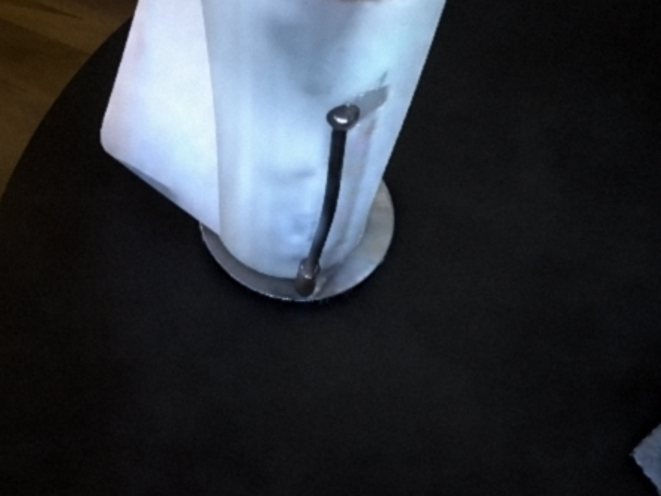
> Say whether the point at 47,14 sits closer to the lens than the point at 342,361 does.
no
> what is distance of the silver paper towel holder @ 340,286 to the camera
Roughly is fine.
Close to 52 cm.
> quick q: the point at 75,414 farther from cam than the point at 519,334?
no
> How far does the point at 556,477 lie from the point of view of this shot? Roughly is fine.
49 cm.
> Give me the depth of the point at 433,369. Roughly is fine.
About 52 cm from the camera.
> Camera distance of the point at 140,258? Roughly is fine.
Roughly 53 cm from the viewpoint.
